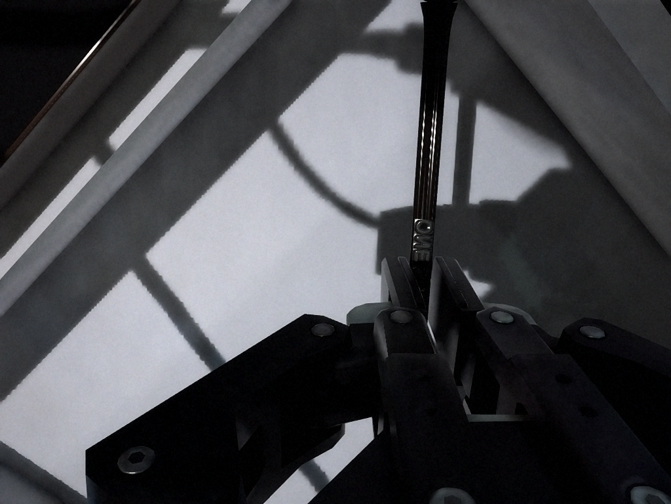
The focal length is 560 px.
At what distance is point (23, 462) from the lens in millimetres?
276

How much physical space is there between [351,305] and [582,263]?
0.105 m

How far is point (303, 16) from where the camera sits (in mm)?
209

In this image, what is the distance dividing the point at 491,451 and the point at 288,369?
0.039 metres

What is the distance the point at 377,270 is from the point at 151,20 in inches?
6.05

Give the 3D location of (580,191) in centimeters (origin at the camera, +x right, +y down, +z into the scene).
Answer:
(10.4, -2.5, 23.7)

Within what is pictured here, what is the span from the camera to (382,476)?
0.279 feet

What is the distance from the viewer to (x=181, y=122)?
22.1 cm

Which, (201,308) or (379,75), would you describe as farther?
(201,308)

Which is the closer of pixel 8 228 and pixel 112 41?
pixel 112 41

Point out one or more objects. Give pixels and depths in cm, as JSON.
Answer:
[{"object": "black coffee scoop", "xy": [432, 69], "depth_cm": 14.9}]

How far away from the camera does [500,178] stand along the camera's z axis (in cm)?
23.4

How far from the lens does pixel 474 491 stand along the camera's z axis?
7.2 cm

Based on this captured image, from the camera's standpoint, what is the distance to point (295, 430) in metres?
0.123

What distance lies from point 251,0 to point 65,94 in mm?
46

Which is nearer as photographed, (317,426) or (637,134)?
(317,426)

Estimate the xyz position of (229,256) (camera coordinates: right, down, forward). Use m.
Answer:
(-0.046, 0.002, 0.242)

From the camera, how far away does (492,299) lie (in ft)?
0.831
